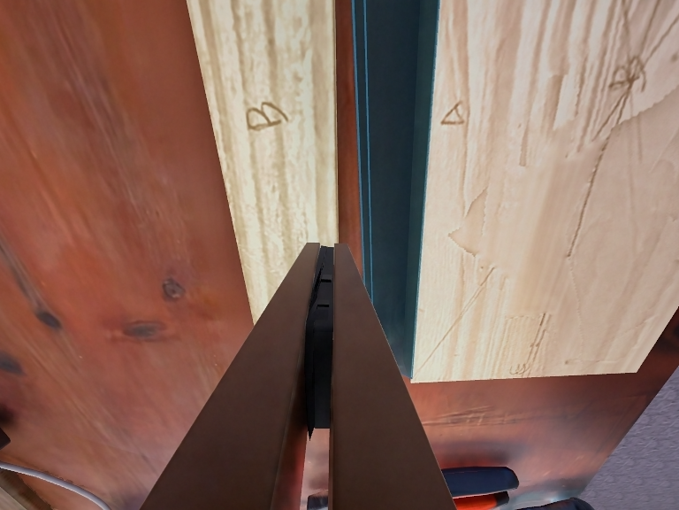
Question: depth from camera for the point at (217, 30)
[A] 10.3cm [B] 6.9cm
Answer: B

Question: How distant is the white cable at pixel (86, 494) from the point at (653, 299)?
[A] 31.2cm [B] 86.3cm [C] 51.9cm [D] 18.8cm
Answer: C

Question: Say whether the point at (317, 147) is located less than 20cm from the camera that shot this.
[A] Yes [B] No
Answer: A

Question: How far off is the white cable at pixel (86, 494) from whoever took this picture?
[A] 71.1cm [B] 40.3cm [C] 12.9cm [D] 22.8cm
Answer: D

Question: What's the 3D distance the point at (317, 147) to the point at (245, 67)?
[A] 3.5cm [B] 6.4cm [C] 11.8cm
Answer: A

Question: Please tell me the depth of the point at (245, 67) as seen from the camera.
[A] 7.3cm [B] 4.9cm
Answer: A

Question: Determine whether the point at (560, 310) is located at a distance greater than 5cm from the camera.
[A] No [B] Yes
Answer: B

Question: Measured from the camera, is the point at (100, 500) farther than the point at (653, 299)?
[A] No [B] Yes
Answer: B

